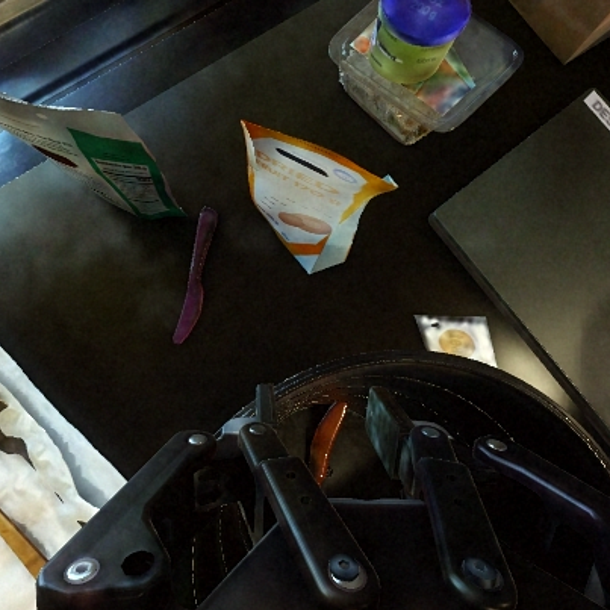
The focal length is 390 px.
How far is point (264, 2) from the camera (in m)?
0.877
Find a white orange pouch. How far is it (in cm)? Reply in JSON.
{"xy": [305, 174], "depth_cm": 35.8}
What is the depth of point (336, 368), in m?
0.214
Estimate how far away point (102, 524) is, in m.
0.082
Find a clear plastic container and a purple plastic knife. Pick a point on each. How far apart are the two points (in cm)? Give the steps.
Clear plastic container: pixel (441, 111), depth ≈ 45.5 cm
Purple plastic knife: pixel (209, 223), depth ≈ 49.2 cm
Offset in the image plane ≈ 30.4 cm
Depth offset = 49.2 - 45.5 = 3.7 cm
Straight-line distance = √(offset in the image plane² + depth offset²) = √(30.4² + 3.7²) = 30.6 cm
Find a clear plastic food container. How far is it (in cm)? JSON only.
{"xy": [400, 130], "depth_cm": 50.1}
